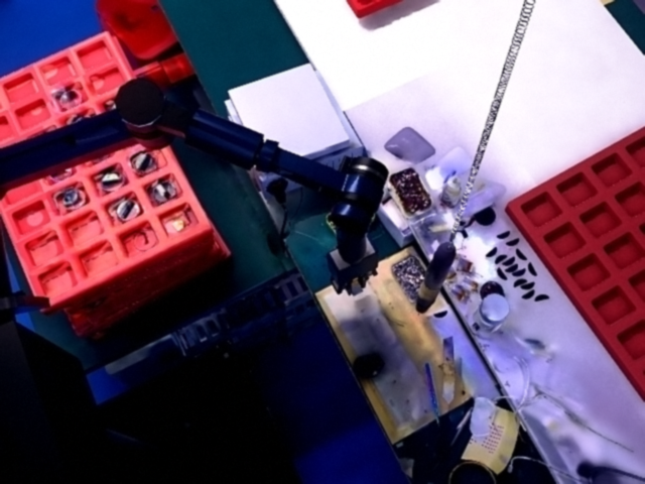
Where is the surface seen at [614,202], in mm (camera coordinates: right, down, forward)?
(563, -77, 1356)

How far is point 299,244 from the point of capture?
1.46m

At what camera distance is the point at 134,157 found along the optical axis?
1.43 meters

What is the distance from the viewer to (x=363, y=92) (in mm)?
1497

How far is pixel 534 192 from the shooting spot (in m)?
1.37

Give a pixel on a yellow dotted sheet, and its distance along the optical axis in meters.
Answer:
(498,448), 1.296 meters

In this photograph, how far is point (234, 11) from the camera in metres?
1.68

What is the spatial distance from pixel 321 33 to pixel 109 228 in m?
0.63

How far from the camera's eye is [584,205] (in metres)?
1.36

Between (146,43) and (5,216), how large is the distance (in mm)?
817

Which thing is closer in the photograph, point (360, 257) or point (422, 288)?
point (360, 257)

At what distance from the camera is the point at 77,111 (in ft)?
4.79

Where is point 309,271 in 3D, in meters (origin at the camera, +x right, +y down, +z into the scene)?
(-0.026, 0.061, 1.440)

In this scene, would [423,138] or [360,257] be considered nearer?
[360,257]

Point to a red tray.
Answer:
[37, 213]

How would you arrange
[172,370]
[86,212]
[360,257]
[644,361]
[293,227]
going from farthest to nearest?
[172,370] → [293,227] → [86,212] → [644,361] → [360,257]

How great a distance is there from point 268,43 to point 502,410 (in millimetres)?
966

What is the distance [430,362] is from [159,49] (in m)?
1.21

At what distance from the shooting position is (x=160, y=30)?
201.8cm
